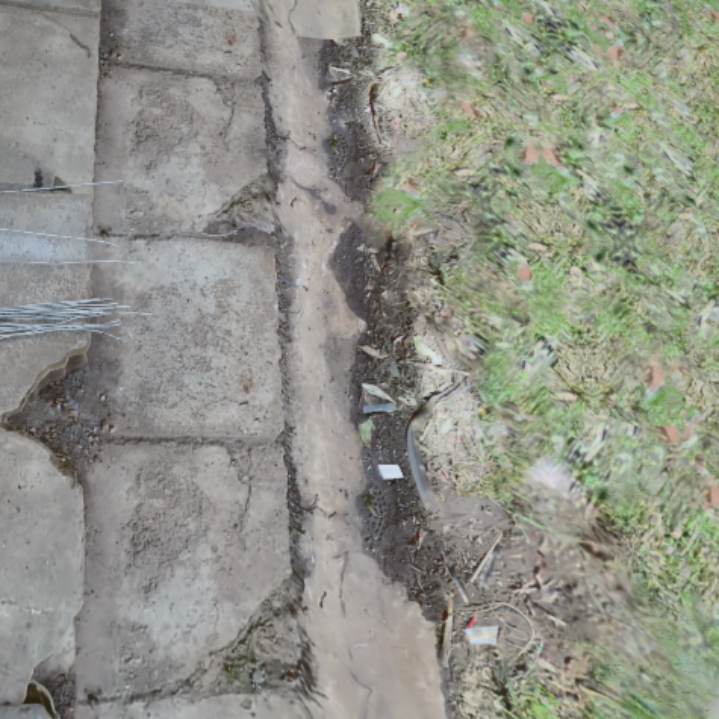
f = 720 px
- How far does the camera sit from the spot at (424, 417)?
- 2.18 meters.
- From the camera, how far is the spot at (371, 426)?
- 2.16 meters.
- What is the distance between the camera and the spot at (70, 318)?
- 1.68 meters.
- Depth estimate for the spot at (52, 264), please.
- 1.70 meters.
